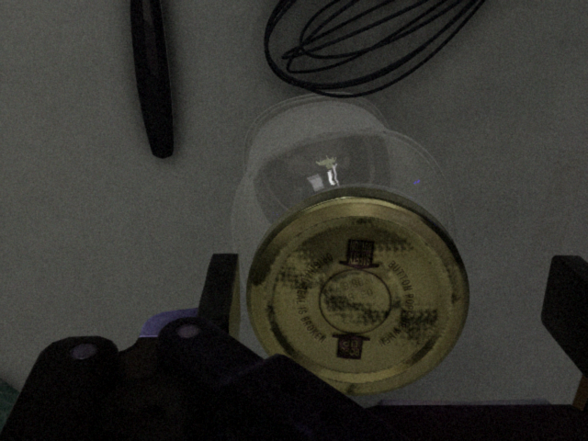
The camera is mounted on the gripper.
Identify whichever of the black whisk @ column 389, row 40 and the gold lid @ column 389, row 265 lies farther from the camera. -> The black whisk.
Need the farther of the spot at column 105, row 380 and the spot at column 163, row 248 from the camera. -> The spot at column 163, row 248.
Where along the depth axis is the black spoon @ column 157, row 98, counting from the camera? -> Roughly 30.6 cm.
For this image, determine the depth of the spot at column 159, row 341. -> Roughly 10.8 cm.
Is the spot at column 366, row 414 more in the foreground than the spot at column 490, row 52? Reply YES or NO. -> YES.
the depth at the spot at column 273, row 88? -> Roughly 31.9 cm.
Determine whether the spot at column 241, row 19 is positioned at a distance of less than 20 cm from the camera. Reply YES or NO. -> NO.
